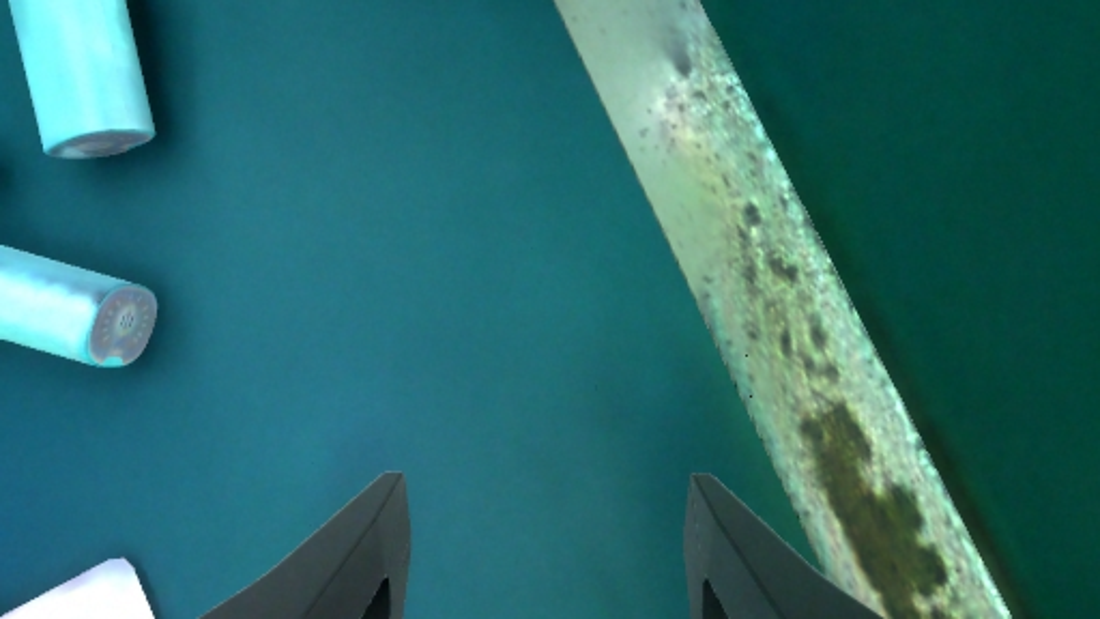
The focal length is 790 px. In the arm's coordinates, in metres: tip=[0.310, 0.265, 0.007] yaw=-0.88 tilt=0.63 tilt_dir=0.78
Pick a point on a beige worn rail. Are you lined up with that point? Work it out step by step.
Beige worn rail: at (832, 418)
Going straight down, the gripper lands at: (571, 464)
Offset right in the picture ≈ 0.067 m
Offset up in the picture ≈ 0.012 m
Picture right, in the arm's axes = (cos(yaw), sin(yaw)) = (cos(-0.88), sin(-0.88)) = (0.637, -0.771)
Picture up, in the arm's axes = (-sin(yaw), cos(yaw)) = (0.771, 0.637)
Move = offset right × picture right + offset up × picture up = 0.067 × (0.637, -0.771) + 0.012 × (0.771, 0.637) = (0.052, -0.044) m
Target = tip + move = (0.310, 0.265) + (0.052, -0.044) = (0.362, 0.221) m
Length of the move = √(0.052² + (-0.044)²) = 0.068 m
Lined up (within 0.02 m)? 0.068 ≥ 0.02, so no
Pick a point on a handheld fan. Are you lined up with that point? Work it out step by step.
Handheld fan: at (48, 304)
Going straight down, the gripper lands at: (571, 464)
Offset right in the picture ≈ -0.125 m
Offset up in the picture ≈ 0.039 m
Picture right, in the arm's axes = (cos(yaw), sin(yaw)) = (cos(-0.88), sin(-0.88)) = (0.637, -0.771)
Picture up, in the arm's axes = (-sin(yaw), cos(yaw)) = (0.771, 0.637)
Move = offset right × picture right + offset up × picture up = -0.125 × (0.637, -0.771) + 0.039 × (0.771, 0.637) = (-0.050, 0.121) m
Target = tip + move = (0.310, 0.265) + (-0.050, 0.121) = (0.260, 0.386) m
Length of the move = √((-0.050)² + 0.121²) = 0.131 m
Lined up (within 0.02 m)? 0.131 ≥ 0.02, so no
